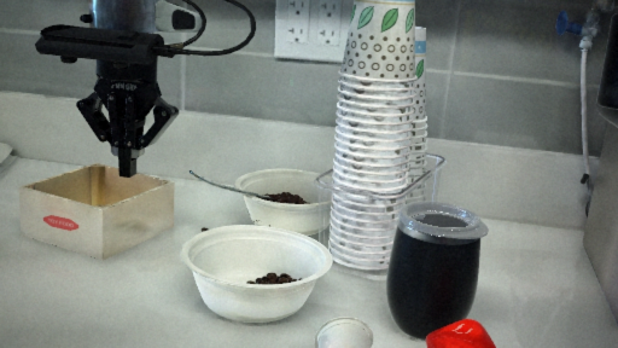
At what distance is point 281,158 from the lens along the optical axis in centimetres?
107.1

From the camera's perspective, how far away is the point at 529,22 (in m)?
0.957

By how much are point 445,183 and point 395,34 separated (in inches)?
13.65

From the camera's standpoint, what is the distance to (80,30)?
765mm

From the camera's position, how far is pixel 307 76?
104.2 centimetres

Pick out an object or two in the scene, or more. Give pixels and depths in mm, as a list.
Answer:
- open-top box (86, 222): 801 mm
- black tumbler (415, 270): 646 mm
- bowl (217, 270): 760 mm

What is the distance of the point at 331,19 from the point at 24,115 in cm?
52.9

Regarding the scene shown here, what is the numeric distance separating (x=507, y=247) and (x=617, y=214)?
0.168 m

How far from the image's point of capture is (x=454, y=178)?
102.4 cm

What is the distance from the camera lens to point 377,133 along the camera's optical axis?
765 millimetres

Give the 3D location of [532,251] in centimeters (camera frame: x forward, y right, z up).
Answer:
(91.9, 29.4, -10.2)

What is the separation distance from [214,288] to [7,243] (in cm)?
31.6

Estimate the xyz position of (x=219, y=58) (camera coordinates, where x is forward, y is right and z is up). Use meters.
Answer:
(1.063, -0.137, 0.175)

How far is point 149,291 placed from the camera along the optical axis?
739 millimetres

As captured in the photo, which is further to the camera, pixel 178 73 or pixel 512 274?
pixel 178 73

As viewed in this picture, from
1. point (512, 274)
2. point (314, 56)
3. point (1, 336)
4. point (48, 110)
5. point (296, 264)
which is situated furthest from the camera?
point (48, 110)

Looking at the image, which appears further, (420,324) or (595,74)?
(595,74)

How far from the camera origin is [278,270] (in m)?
0.775
